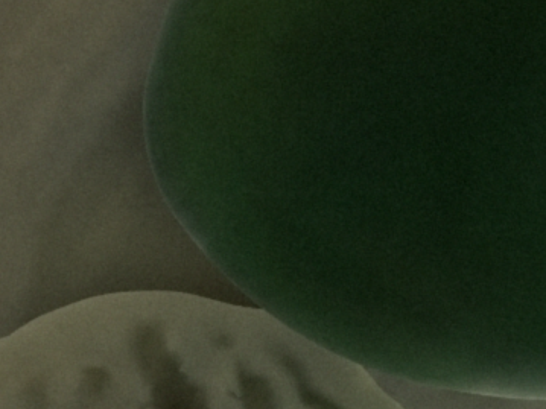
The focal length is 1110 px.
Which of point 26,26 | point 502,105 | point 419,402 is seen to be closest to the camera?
point 502,105

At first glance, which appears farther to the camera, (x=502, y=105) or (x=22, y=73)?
(x=22, y=73)

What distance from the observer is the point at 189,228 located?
0.322ft

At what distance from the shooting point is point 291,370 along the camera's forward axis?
4.33 inches

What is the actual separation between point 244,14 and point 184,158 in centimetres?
1.4

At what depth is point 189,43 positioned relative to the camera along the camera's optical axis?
8.9cm

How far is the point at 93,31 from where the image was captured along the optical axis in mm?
122

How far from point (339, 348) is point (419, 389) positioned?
6.2cm

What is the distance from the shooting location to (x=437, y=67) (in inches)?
2.97

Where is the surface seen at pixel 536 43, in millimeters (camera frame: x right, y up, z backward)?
(17, 10, -73)

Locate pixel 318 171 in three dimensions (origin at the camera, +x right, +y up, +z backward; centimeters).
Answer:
(0.3, 0.2, -8.1)

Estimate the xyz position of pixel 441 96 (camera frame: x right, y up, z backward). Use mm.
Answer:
(11, 7, -76)

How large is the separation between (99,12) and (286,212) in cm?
4.7

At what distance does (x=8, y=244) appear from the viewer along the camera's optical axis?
0.440 ft

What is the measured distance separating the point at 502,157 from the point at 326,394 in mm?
42

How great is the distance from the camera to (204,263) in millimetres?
142

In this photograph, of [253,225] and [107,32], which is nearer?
[253,225]

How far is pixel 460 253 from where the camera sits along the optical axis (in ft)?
0.260

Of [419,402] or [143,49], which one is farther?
[419,402]

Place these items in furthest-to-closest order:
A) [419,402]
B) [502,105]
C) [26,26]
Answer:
[419,402]
[26,26]
[502,105]

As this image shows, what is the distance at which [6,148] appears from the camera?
12.6 centimetres

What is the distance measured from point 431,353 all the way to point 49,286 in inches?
2.59
